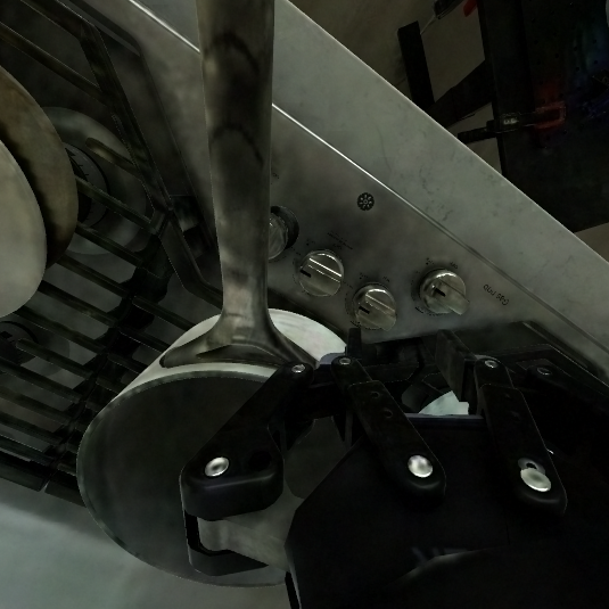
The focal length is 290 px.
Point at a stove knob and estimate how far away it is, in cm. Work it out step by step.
Position in the image: (314, 266)
Edges: (298, 273), (343, 273)
Apparent size = 343 - 298 = 45 px
True size ≈ 4.2 cm
Depth = focal length * true size / apparent size = 290 * 4.2 / 45 = 27.1 cm
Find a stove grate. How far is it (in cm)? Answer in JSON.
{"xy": [1, 465], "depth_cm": 32.4}
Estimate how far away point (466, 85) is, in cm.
64.9
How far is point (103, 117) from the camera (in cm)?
27.3
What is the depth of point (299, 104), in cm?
25.6
